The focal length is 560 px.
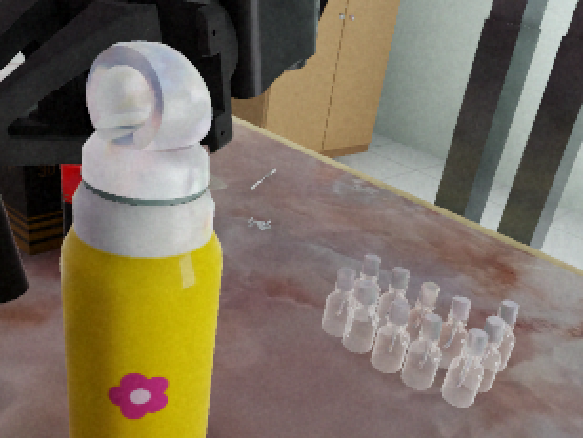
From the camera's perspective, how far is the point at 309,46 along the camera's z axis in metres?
0.381

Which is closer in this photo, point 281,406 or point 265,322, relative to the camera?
point 281,406

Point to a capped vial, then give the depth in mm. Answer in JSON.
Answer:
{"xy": [383, 351], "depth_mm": 347}

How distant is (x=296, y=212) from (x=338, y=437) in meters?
0.300

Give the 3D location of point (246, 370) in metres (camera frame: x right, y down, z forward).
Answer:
(-0.027, 0.093, 0.341)

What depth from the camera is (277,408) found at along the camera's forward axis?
0.314 meters

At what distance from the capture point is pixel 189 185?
0.158 m

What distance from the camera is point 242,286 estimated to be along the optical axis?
428 millimetres

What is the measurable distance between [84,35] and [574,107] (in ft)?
1.819

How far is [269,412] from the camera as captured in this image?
1.019 feet

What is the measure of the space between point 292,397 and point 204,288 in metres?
0.178

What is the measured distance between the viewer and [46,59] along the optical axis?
0.213 m

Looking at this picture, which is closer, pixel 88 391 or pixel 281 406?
pixel 88 391

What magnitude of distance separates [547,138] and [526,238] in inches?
4.98

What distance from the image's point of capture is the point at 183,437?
189 millimetres

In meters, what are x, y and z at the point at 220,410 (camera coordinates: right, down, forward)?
(-0.039, 0.106, 0.308)

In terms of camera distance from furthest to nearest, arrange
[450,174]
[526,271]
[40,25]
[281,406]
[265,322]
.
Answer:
1. [450,174]
2. [526,271]
3. [265,322]
4. [281,406]
5. [40,25]

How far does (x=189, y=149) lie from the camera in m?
0.159
